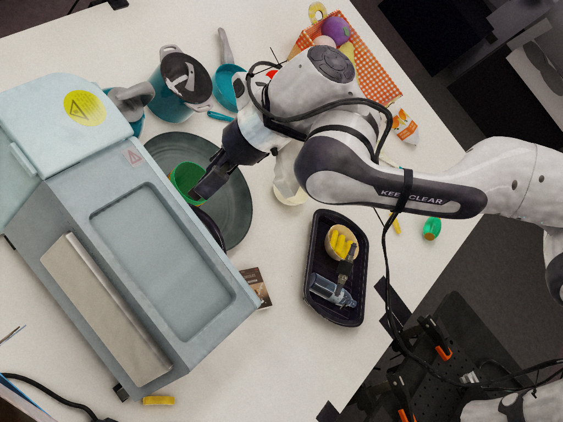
(1) How far is the teal pot located at [165, 106] from where the picture was taken?
Solution: 1.4 metres
(2) For the log: distance between the surface at [553, 269] and the teal pot located at [165, 106]?
Solution: 0.8 metres
(3) From this vantage point, how far off is the toy juice carton located at [411, 133]?
Solution: 1.8 metres
(4) Quick one: the teal kettle located at [142, 87] or the light blue toaster oven located at [147, 271], which is farther out from the camera?
Solution: The teal kettle
(5) farther from camera: the cookware located at [181, 84] or the surface at [160, 209]?
Solution: The cookware located at [181, 84]
